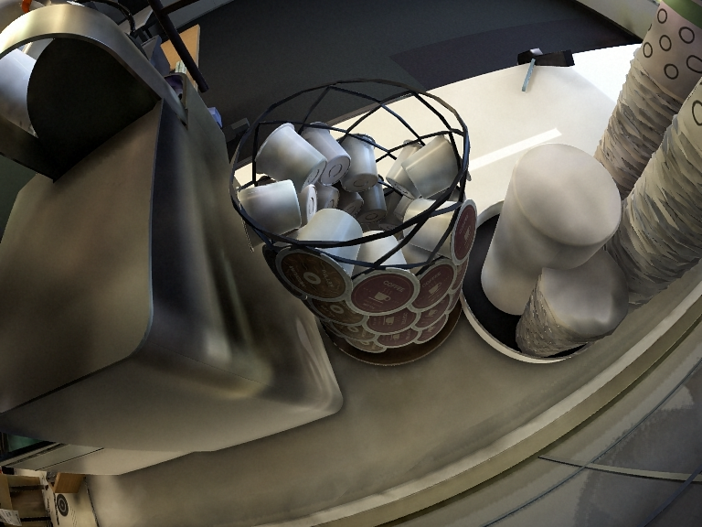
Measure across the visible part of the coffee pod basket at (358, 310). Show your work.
True size ≈ 16.5 cm
Opposite edges: (246, 234), (477, 211)
Apparent size = √((477 - 246)² + (234 - 211)²) = 232 px
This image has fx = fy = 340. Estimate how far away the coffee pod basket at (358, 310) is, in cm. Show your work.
Distance = focal length × true size / apparent size = 340 × 16.5 / 232 = 24.2 cm
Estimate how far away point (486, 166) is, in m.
0.514
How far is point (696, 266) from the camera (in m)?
0.350
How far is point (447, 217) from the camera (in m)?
0.225
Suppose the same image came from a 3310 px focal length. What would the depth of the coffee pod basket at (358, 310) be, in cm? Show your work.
Distance = focal length × true size / apparent size = 3310 × 16.5 / 232 = 235.4 cm
